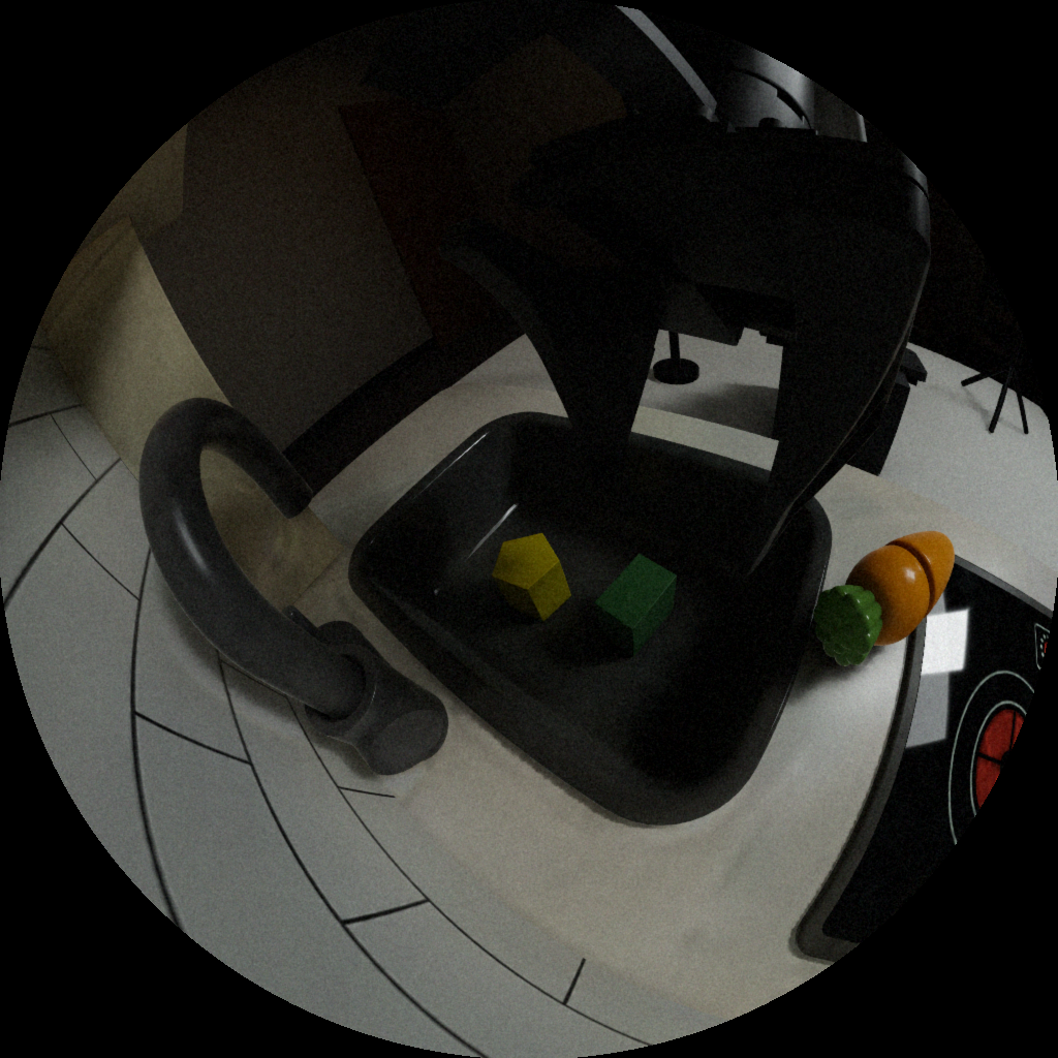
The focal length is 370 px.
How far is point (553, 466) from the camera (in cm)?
27.3
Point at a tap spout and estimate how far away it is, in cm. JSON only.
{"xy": [181, 552], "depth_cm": 5.7}
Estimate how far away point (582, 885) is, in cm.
8.1
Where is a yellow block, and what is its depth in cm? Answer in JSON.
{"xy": [514, 573], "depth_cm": 20.6}
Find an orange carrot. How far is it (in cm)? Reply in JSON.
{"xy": [899, 602], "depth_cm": 7.8}
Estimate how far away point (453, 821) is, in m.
0.11
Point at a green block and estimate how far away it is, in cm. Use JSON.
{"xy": [617, 607], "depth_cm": 17.7}
